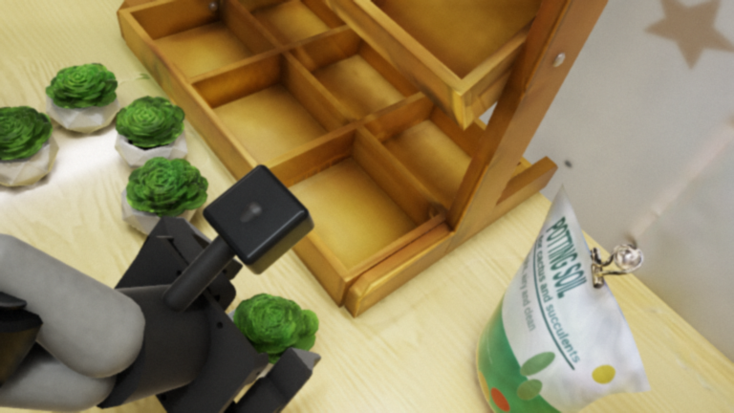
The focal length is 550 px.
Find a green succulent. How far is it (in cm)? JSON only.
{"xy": [184, 196], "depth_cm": 46.8}
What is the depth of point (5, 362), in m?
0.223
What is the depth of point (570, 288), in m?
0.357
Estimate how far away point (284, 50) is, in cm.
59.9
